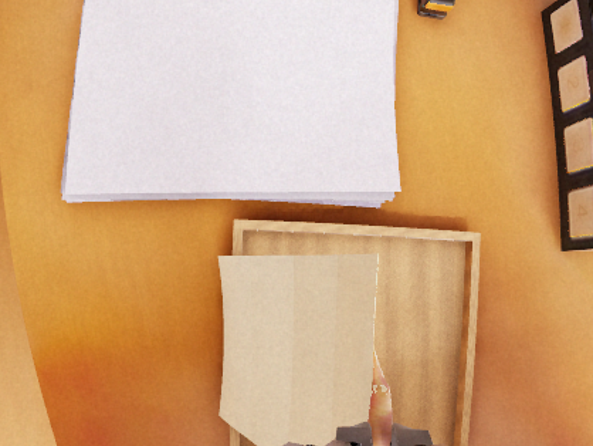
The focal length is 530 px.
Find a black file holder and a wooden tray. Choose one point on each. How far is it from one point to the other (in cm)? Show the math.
Black file holder: pixel (583, 117), depth ≈ 47.9 cm
Wooden tray: pixel (295, 227), depth ≈ 46.4 cm
Gap across the image ≈ 30.4 cm
Depth gap = 47.9 − 46.4 = 1.5 cm
Distance = √(gap across the image² + depth gap²) = √(30.4² + 1.5²) = 30.4 cm
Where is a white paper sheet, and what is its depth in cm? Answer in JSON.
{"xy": [281, 94], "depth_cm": 46.7}
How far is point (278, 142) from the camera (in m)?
0.465
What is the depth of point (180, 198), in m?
0.448
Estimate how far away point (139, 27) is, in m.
0.427
